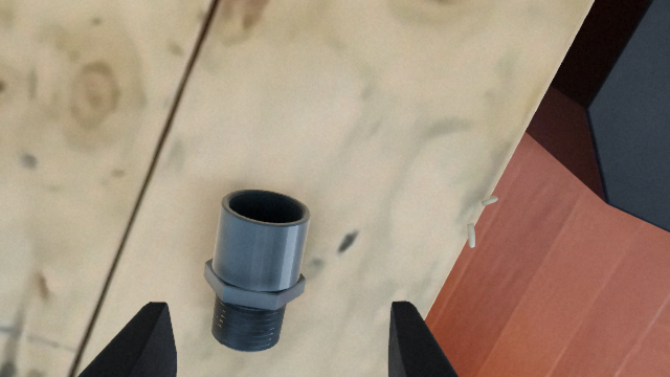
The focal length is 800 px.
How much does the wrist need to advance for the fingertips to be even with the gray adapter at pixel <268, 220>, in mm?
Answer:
98 mm
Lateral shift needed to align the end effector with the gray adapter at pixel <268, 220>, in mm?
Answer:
12 mm to the left
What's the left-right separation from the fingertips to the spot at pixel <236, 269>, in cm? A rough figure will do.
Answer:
2 cm to the left
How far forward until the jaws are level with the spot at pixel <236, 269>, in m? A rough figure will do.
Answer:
0.07 m
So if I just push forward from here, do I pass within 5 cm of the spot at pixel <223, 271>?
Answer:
No
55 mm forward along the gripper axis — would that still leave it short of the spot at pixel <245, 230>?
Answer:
Yes
